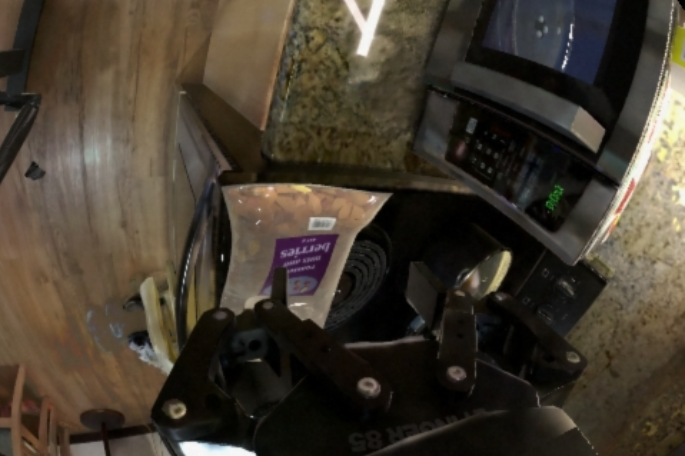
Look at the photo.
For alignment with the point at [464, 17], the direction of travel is right.
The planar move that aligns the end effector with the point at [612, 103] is 23.6 cm to the right and 14.0 cm up.
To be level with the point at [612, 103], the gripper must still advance 1.0 cm.
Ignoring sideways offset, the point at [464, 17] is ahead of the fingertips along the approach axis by 17.0 cm.
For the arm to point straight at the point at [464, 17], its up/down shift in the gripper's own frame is 24.0 cm up.
